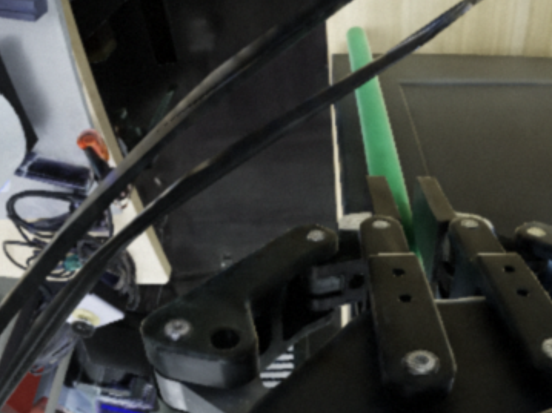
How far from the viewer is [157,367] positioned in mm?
86

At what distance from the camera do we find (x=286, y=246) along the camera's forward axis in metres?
0.114

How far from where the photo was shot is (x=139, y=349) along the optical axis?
5.345 feet

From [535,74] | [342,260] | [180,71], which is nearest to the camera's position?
[342,260]

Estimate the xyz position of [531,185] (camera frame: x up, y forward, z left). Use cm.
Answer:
(0.8, 21.4, -13.3)

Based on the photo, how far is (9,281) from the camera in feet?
5.461

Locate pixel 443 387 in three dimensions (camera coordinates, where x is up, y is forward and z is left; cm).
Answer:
(-2.9, 6.5, -2.6)

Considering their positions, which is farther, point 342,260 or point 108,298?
point 108,298

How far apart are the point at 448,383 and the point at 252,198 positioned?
1.659m

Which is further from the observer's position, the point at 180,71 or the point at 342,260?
the point at 180,71

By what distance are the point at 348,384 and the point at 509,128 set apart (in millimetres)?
231

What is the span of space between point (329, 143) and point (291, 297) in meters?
1.417

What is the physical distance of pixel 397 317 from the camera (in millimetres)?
81

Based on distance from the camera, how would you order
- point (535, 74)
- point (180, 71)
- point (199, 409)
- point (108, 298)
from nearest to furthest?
1. point (199, 409)
2. point (535, 74)
3. point (108, 298)
4. point (180, 71)

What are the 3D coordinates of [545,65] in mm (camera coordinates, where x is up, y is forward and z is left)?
(107, 305, -214)

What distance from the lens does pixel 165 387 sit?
0.087 meters

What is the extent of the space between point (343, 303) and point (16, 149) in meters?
0.448

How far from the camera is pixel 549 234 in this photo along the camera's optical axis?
111 mm

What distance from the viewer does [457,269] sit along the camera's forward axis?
113mm

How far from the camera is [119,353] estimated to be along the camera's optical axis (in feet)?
5.526

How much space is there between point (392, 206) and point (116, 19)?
1324mm
